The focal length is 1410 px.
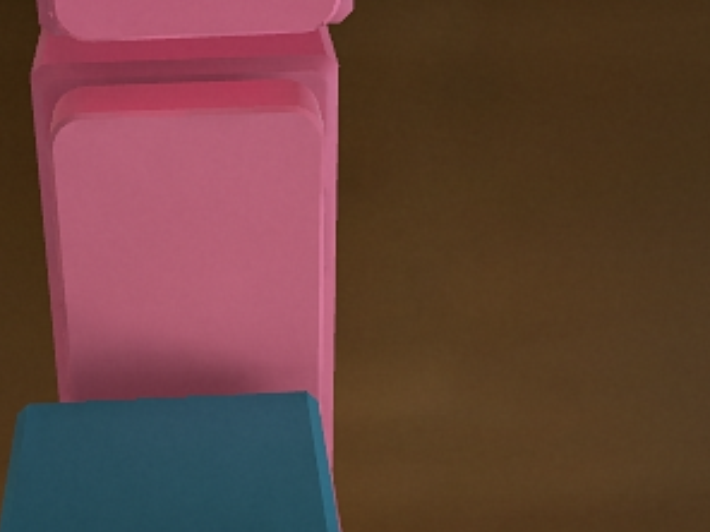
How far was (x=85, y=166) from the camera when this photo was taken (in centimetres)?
8.7

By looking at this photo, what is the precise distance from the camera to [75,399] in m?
0.095

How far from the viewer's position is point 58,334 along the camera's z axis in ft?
0.324

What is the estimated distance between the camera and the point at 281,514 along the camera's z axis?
0.273 feet

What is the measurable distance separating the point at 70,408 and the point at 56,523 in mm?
12

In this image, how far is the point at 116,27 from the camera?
0.272ft

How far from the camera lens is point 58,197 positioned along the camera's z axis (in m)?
0.088

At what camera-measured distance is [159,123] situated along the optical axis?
86 mm

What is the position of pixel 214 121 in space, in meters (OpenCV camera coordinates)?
(-0.009, -0.009, 0.087)

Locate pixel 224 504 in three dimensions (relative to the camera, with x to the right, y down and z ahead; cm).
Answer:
(-0.8, 1.4, 8.4)

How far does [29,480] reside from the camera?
8.5 centimetres

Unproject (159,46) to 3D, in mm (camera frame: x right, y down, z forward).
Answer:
(-13, -14, 92)

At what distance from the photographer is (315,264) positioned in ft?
0.303

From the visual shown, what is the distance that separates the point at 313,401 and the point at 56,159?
0.023 m

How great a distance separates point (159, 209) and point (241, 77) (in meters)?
0.010
